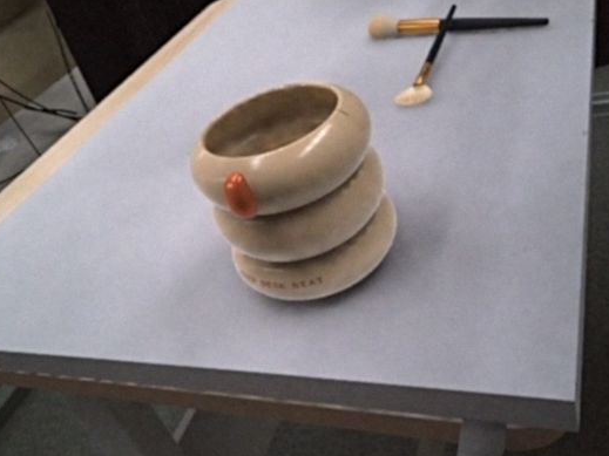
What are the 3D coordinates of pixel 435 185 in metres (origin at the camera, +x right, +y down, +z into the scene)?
(0.088, -0.028, 0.436)

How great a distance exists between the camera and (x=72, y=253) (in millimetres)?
514

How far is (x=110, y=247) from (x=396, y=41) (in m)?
0.356

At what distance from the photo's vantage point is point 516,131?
18.04 inches

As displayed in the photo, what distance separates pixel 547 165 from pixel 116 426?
42.4 centimetres

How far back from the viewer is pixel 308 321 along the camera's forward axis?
36.8 centimetres

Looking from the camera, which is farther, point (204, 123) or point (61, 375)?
point (204, 123)

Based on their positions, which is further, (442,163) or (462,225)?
(442,163)

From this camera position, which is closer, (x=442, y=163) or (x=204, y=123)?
(x=442, y=163)

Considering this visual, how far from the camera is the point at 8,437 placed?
130.9 cm

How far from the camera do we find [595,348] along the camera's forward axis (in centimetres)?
106.2

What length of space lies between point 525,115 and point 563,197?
10.7 centimetres

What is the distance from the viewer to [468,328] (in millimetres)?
328

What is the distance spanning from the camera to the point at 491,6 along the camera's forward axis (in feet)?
2.152

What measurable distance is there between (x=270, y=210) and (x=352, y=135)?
0.057 metres

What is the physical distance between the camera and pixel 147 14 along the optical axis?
1.783 m

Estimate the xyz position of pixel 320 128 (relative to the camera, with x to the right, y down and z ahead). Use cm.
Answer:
(0.8, -5.1, 32.8)
